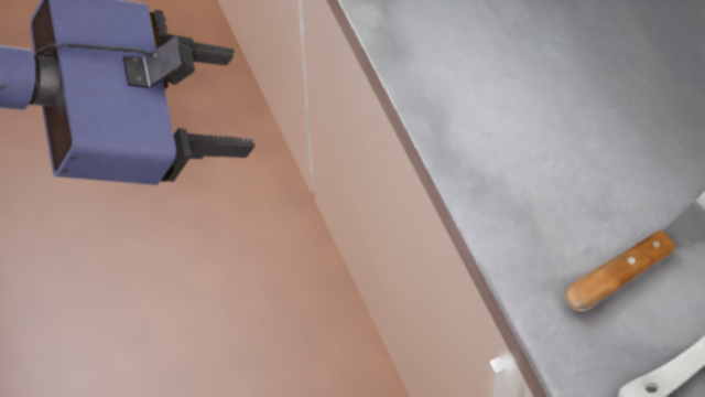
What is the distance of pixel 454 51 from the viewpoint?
6.233 ft

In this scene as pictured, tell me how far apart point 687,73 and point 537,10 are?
15.7 centimetres

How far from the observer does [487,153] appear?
6.038ft

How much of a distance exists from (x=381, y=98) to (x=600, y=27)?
0.724 feet

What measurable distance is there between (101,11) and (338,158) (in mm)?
784

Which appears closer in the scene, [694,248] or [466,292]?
[694,248]

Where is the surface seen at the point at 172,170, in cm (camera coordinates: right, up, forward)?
(-13.8, 2.2, 153.3)

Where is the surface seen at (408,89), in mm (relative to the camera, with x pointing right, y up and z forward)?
(52, 102, 1878)

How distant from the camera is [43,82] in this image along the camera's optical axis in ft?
4.92

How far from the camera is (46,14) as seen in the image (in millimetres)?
1540

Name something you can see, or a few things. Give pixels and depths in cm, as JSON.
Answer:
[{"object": "spatula", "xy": [691, 226], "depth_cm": 179.1}]

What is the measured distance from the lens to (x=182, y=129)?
1529 millimetres

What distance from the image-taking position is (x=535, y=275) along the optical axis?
5.823 ft

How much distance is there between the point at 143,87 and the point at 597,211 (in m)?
0.48

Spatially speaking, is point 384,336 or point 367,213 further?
point 384,336

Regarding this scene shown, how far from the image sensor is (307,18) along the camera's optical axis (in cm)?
219.3

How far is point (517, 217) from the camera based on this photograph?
5.922 ft
